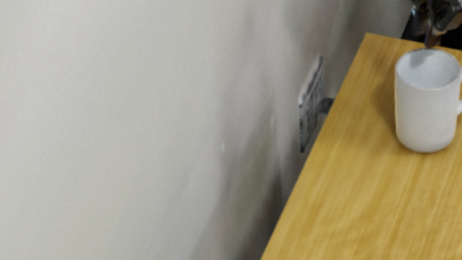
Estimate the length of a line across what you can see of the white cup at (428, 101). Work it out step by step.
Real size ≈ 14.2 cm
Edges: (410, 148), (448, 52)
Size in the image = √((448 − 410)² + (148 − 52)²) = 103 px
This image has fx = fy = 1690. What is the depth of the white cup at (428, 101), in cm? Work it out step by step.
Distance from the camera = focal length × real size / size in the image = 1690 × 14.2 / 103 = 233.0 cm
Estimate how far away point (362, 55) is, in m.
2.506
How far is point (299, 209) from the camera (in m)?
2.268
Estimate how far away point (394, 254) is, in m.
2.205
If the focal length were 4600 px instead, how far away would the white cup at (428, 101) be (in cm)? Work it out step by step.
Distance from the camera = focal length × real size / size in the image = 4600 × 14.2 / 103 = 634.2 cm
